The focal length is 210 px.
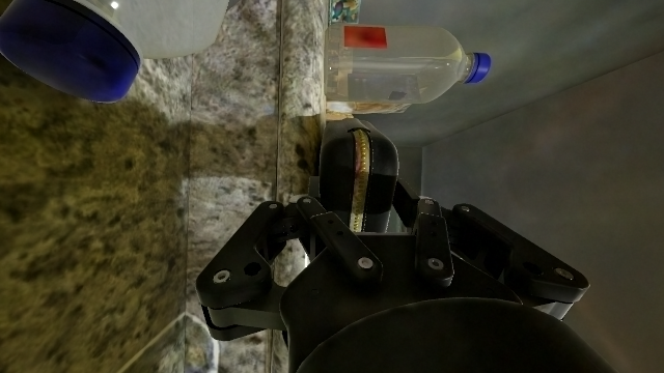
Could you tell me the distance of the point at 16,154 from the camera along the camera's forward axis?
0.269 feet

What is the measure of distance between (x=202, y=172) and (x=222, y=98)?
0.223 feet

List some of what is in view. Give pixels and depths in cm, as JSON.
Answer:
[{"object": "bottle", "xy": [435, 64], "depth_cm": 20.3}]

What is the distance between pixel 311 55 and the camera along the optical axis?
0.178 m

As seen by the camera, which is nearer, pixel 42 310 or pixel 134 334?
pixel 42 310

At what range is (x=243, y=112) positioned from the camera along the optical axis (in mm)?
186

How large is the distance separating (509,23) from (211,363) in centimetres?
157.0

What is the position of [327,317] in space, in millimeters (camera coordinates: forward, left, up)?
(61, 1, -38)

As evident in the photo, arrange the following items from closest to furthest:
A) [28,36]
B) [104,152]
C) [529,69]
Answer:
[28,36], [104,152], [529,69]

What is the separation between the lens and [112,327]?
4.79 inches

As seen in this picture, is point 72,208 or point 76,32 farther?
point 72,208

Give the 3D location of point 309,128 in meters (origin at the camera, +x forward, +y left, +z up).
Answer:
(0.178, 0.019, 0.049)

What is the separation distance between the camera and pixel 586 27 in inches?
39.71

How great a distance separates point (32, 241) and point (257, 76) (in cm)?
16.8

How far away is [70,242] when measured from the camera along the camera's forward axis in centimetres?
10.0

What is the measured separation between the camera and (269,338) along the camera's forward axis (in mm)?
187

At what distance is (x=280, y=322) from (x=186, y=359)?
0.637 feet

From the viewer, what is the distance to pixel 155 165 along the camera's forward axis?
5.84 inches
